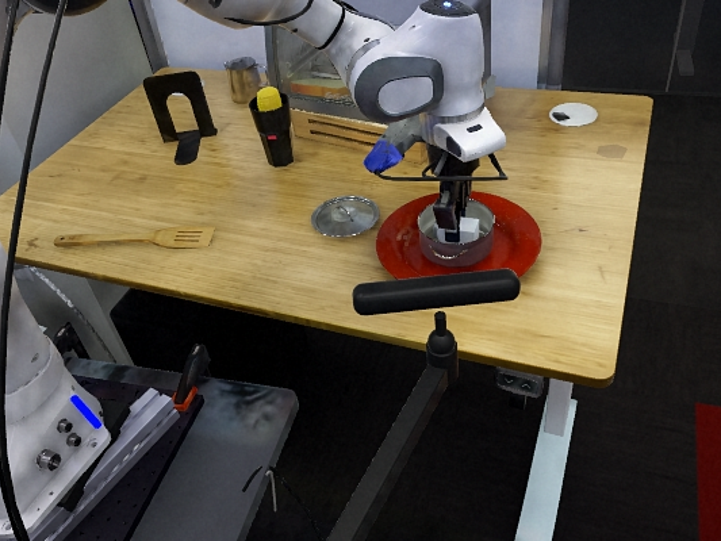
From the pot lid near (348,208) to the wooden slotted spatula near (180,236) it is 30 cm.
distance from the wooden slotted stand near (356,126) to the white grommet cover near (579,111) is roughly 45 cm
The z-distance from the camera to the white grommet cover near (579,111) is 132 cm.
